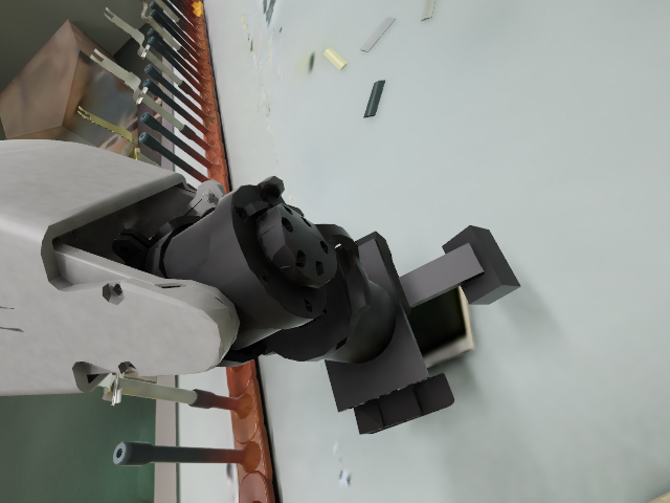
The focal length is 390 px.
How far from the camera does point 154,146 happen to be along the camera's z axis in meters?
0.54

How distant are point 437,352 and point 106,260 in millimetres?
279

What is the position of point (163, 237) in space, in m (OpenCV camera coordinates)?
(-0.071, -0.006, 0.163)

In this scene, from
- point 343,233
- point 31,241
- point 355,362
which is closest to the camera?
point 31,241

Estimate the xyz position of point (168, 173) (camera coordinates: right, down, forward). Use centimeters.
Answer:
(-8.1, -3.8, 19.1)

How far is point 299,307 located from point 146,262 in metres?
0.06

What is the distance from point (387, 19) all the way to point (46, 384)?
2.139ft

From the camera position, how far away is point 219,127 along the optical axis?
740mm

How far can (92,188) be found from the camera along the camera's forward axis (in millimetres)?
154

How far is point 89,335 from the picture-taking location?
0.433 ft

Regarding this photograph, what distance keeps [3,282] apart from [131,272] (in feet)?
0.14

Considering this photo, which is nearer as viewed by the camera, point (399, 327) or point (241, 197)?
point (241, 197)

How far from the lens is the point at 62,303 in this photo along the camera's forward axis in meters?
0.13

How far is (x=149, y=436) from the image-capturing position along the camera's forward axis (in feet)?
5.78

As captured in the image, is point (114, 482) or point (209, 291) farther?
point (114, 482)

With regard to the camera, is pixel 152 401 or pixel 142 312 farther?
pixel 152 401

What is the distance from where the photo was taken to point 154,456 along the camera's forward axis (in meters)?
0.30

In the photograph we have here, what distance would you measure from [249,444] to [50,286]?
0.32 meters

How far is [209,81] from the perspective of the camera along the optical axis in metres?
0.85

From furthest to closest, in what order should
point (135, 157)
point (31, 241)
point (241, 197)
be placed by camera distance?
1. point (135, 157)
2. point (241, 197)
3. point (31, 241)

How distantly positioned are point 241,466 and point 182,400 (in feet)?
0.31

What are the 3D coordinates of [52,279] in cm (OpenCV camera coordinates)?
(-9.0, 0.9, 12.7)

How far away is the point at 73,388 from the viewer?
0.14 metres
